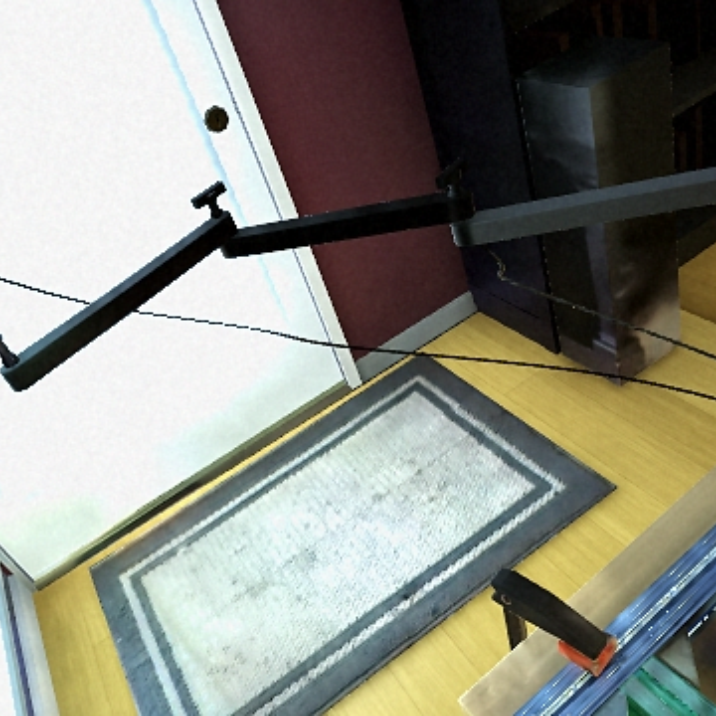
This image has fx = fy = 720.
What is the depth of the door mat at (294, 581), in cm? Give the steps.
Actual size ~ 114.4 cm
Edge pixels: (129, 689), (534, 427)
Size in the image = sqrt((534 - 129)**2 + (689 - 427)**2) = 482 px
Distance from the camera = focal length * actual size / size in the image = 720 * 114.4 / 482 = 170.9 cm
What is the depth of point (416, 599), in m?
1.575
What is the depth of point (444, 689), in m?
1.412
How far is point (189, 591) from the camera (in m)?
1.785
